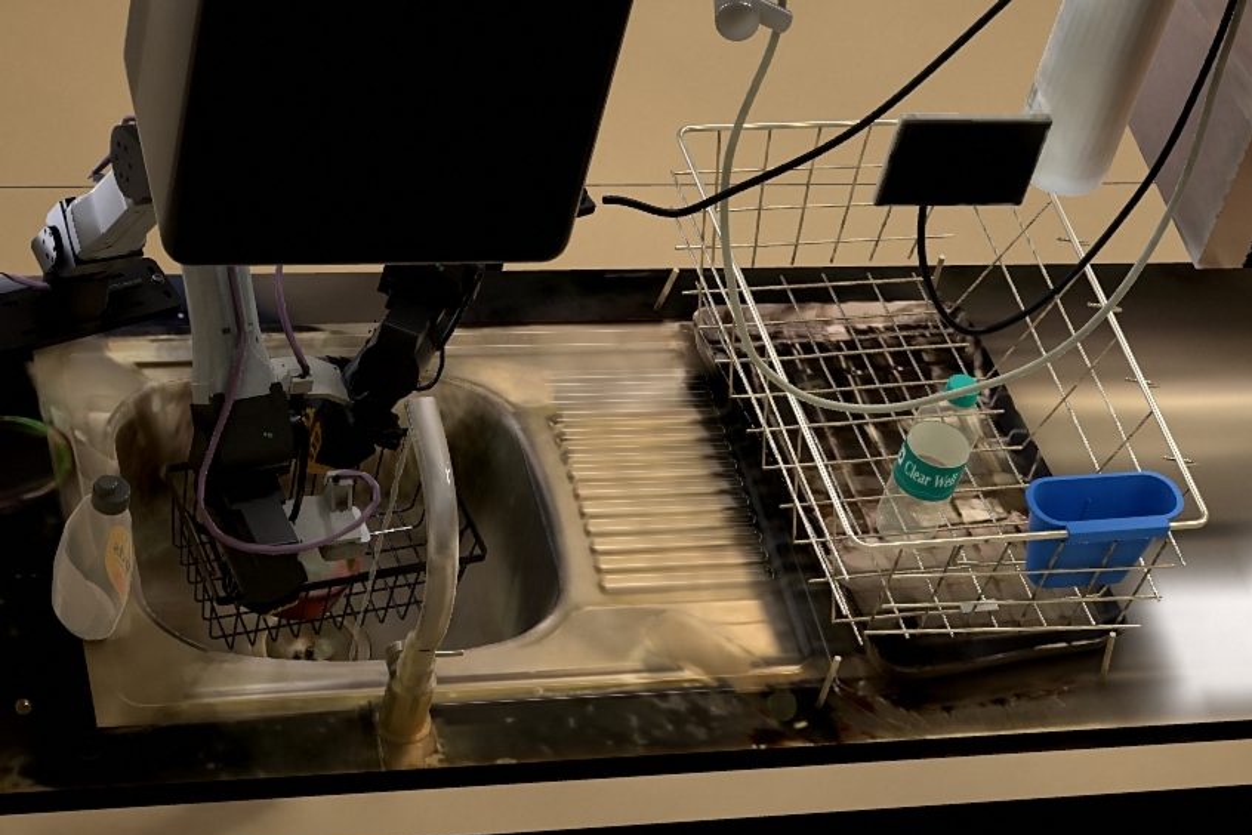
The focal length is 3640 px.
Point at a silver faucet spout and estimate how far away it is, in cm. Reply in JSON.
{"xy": [447, 536], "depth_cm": 303.2}
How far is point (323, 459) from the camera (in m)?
3.376
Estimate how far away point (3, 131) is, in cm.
485.1
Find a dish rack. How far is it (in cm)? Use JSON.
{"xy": [949, 615], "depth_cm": 340.3}
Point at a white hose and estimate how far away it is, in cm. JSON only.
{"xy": [745, 338], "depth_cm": 292.2}
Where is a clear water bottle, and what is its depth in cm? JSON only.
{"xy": [955, 428], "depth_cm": 326.8}
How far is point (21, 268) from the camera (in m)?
4.679
